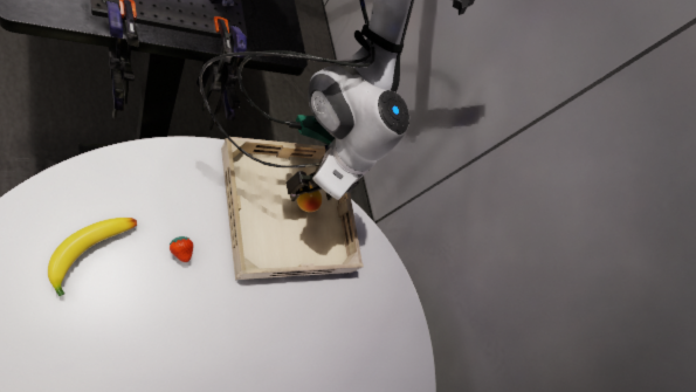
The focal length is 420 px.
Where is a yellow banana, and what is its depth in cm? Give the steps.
Location: (100, 234)
Edge pixels: (49, 281), (115, 217)
Apparent size = √((115 − 49)² + (281 − 217)²) = 92 px
Actual size ≈ 15.1 cm
Depth = focal length × actual size ÷ apparent size = 420 × 15.1 ÷ 92 = 68.9 cm
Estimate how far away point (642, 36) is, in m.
0.99
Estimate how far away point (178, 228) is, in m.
0.85
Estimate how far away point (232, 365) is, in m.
0.82
